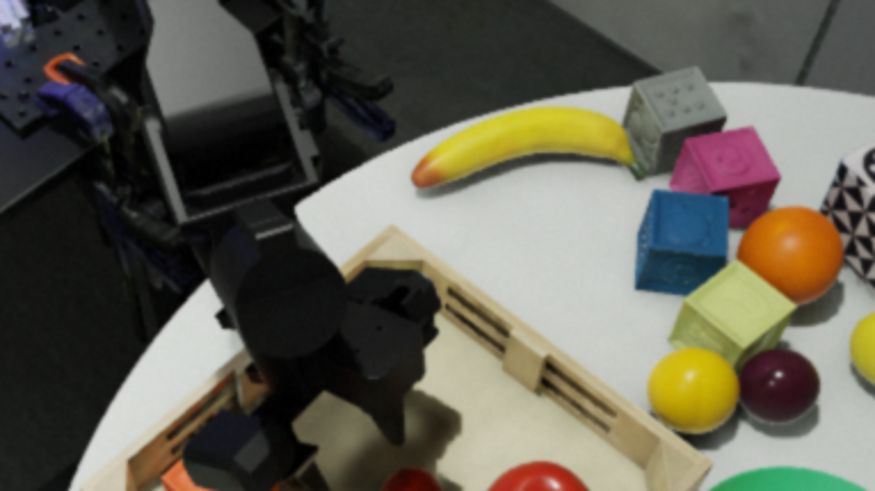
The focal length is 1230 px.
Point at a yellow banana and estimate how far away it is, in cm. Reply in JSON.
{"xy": [460, 161], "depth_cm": 95.6}
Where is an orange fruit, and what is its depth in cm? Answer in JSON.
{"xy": [793, 263], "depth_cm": 85.6}
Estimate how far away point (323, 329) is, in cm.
61.0
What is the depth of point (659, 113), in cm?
94.2
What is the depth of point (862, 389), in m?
0.873
